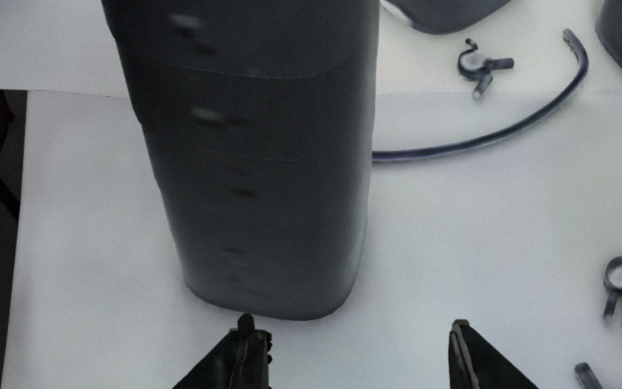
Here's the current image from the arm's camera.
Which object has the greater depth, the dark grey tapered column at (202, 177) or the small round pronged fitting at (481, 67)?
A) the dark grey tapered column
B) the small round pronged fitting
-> B)
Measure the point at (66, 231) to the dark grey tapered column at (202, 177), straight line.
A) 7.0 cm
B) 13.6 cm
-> B)
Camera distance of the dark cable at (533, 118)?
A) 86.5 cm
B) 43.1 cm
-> B)
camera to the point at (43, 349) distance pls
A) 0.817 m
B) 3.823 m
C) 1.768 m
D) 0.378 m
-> D)
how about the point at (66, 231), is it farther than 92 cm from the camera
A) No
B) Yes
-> A)
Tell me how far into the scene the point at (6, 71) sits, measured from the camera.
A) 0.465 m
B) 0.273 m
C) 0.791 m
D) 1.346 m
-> A)
